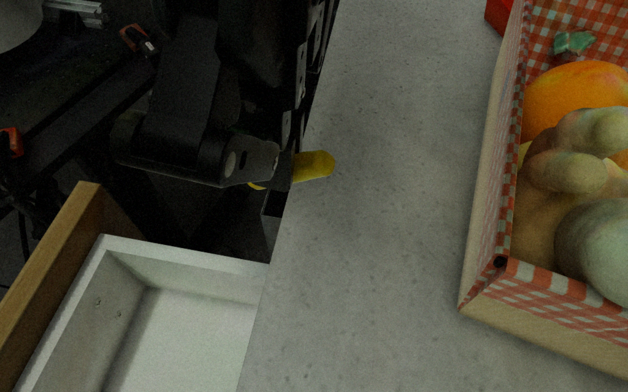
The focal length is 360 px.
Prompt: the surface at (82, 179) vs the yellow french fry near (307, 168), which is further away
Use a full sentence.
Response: Of the surface at (82, 179) and the yellow french fry near (307, 168), the one sitting further away is the surface at (82, 179).

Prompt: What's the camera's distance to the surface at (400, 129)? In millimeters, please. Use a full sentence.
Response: The estimated depth of the surface at (400, 129) from the camera is 278 millimetres.

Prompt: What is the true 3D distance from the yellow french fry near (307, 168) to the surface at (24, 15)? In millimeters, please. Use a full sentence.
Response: As the crow flies, the yellow french fry near (307, 168) to the surface at (24, 15) is 495 millimetres.

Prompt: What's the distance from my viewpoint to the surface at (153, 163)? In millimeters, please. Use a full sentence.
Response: From where the picture was taken, the surface at (153, 163) is about 74 millimetres away.

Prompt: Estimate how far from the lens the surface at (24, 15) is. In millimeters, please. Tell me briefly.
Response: The surface at (24, 15) is at a depth of 439 millimetres.

